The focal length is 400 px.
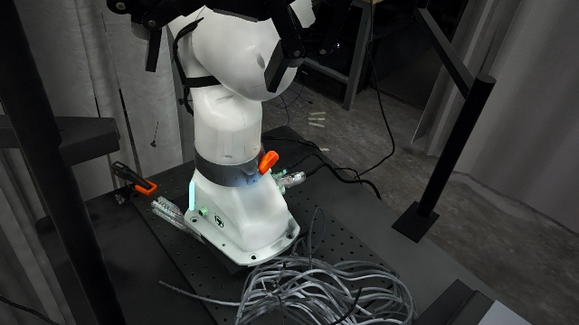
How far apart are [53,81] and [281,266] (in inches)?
30.43

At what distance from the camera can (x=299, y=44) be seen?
28.5 centimetres

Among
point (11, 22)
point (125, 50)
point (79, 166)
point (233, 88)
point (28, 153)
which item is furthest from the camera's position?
point (79, 166)

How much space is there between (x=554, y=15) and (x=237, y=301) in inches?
73.49

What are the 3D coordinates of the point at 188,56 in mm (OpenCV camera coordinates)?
(-145, -153, 574)

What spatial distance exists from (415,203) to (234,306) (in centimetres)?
45.4

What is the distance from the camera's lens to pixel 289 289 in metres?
0.661

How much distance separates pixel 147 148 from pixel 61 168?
0.839 meters

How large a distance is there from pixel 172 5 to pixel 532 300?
201.2 centimetres

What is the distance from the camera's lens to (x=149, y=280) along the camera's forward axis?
2.218 ft

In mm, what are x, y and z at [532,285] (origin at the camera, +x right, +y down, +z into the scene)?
(1099, 559, 1810)

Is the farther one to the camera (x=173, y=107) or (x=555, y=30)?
(x=555, y=30)

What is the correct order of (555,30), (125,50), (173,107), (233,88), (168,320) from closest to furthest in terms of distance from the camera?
1. (233,88)
2. (168,320)
3. (125,50)
4. (173,107)
5. (555,30)

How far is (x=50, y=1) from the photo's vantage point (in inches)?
33.75

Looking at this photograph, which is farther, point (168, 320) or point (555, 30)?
point (555, 30)

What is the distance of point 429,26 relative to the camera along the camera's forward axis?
871 millimetres

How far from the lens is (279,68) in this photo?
30.2 cm

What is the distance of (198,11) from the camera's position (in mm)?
522

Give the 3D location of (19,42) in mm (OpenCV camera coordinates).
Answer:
(-166, -74, 246)

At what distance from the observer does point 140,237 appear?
74.2cm

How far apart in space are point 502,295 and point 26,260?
1787 millimetres

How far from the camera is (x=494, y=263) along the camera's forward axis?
74.26 inches

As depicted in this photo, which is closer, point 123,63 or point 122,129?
point 123,63
